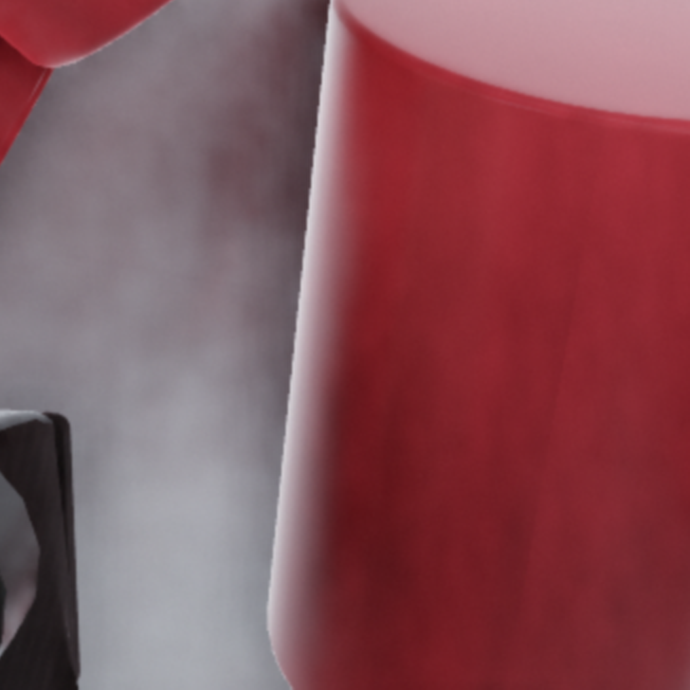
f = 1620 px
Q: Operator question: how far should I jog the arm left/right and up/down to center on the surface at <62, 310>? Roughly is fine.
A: 3 cm left / 1 cm up.
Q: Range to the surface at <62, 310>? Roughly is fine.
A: 13 cm.
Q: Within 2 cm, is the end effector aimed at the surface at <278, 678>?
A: No.
